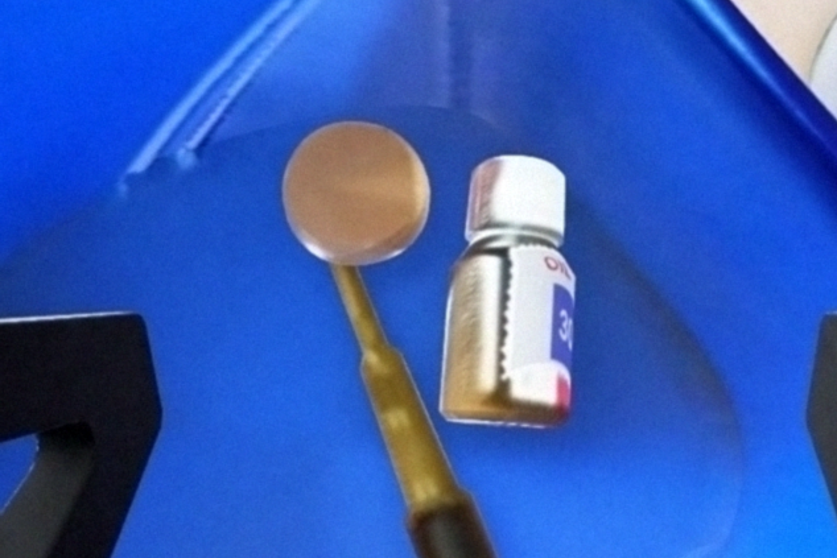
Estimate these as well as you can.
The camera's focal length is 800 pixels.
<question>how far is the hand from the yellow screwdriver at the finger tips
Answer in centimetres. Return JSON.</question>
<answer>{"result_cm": 12.4}</answer>
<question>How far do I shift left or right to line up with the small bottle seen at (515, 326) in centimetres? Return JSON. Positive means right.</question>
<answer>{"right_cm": 0.5}</answer>
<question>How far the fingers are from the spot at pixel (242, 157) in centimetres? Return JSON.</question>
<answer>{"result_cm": 17.2}</answer>
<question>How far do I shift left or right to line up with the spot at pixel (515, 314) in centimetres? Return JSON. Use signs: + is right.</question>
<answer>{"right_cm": 0.5}</answer>
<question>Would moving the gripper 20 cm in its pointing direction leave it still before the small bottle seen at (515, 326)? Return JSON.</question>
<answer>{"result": false}</answer>
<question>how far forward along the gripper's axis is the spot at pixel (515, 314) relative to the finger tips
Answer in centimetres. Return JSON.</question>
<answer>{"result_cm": 9.9}</answer>
